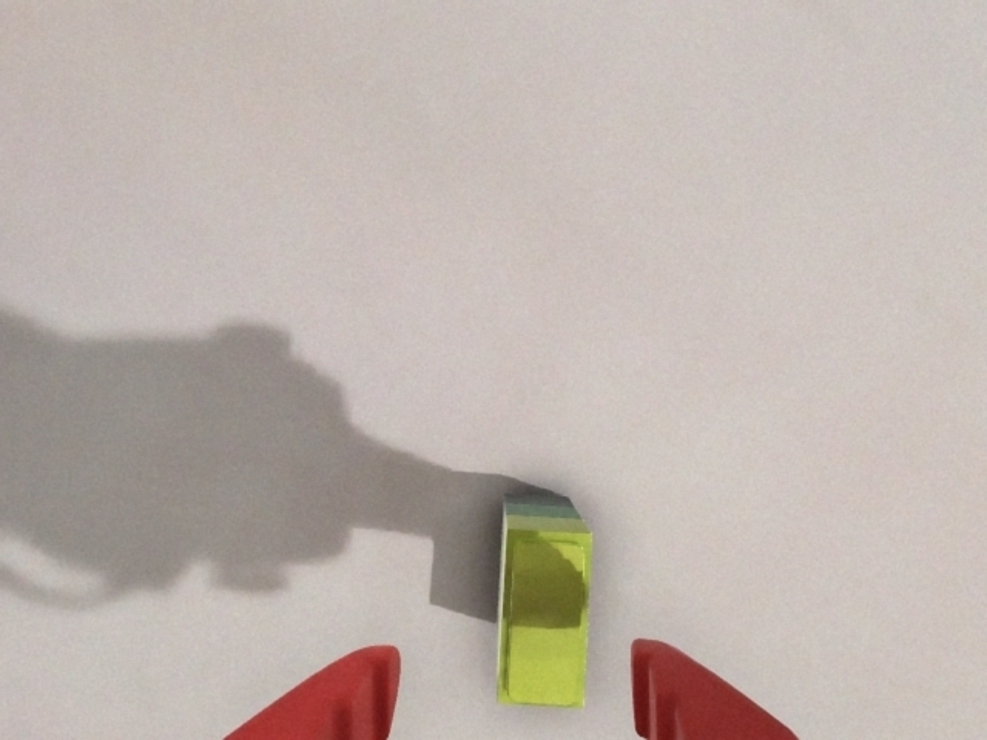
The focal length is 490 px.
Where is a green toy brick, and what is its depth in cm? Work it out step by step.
Pixel: (551, 560)
Endpoints: (498, 598), (588, 602)
Apparent size = sqrt((588 - 498)^2 + (602 - 598)^2) = 90 px
Physical size: about 1.7 cm
Depth = focal length * physical size / apparent size = 490 * 1.7 / 90 = 9.3 cm
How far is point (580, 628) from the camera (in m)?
0.088
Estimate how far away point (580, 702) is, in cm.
8.9
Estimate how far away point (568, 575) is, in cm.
8.8
